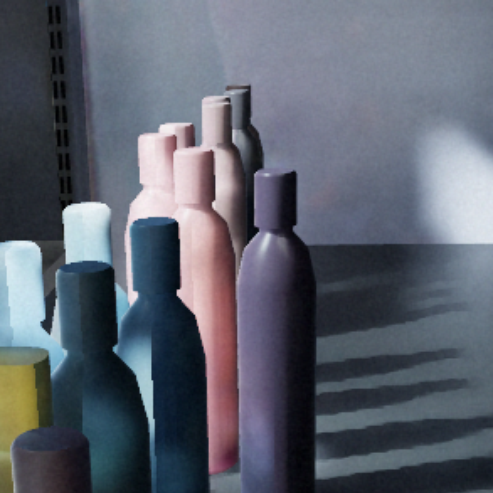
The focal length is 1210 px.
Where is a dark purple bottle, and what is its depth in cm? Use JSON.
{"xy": [275, 328], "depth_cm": 64.2}
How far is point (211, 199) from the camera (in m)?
0.69
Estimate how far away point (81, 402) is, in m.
0.44
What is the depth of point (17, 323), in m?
0.47
